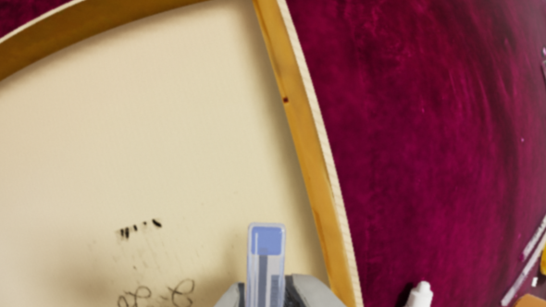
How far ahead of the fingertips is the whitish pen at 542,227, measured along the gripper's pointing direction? Approximately 7.0 cm.
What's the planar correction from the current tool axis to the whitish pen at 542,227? Move the gripper 36.0 cm right and 9.1 cm down.
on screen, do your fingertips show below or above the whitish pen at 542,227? The fingertips appear below the whitish pen at 542,227 in the frame.
